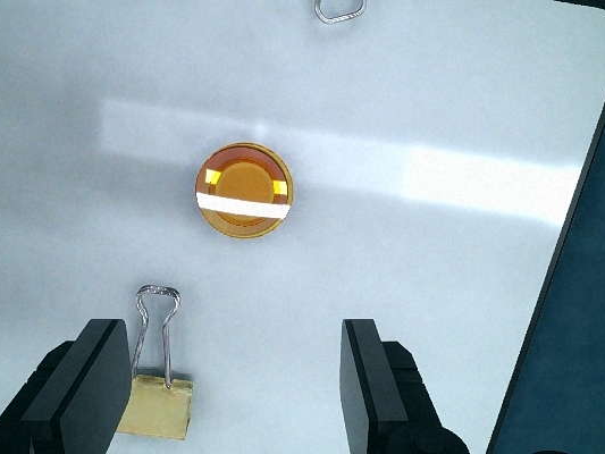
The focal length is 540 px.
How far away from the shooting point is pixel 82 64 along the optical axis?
0.541 feet

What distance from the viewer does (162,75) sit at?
0.17 metres

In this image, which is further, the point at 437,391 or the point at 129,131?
the point at 437,391

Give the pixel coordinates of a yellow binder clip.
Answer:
[161, 405]

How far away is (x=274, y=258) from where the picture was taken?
18.8cm

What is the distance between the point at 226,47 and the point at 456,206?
0.300 feet

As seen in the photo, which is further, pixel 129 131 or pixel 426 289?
pixel 426 289

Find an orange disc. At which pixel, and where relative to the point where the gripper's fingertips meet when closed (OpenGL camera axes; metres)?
[242, 171], offset (-0.002, 0.048, -0.040)

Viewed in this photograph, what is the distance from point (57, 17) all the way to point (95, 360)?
110 mm

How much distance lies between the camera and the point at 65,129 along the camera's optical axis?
171mm

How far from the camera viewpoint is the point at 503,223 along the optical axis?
18.6cm

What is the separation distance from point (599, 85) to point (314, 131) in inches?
3.54

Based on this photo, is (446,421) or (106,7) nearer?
(106,7)

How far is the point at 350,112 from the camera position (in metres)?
0.17

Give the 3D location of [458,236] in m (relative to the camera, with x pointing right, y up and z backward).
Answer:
(0.053, -0.003, -0.187)

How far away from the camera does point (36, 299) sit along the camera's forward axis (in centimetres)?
19.0

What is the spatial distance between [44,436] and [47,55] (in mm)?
121

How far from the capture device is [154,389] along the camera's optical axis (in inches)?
7.72

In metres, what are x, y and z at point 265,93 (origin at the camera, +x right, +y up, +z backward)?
(-0.012, 0.042, -0.170)
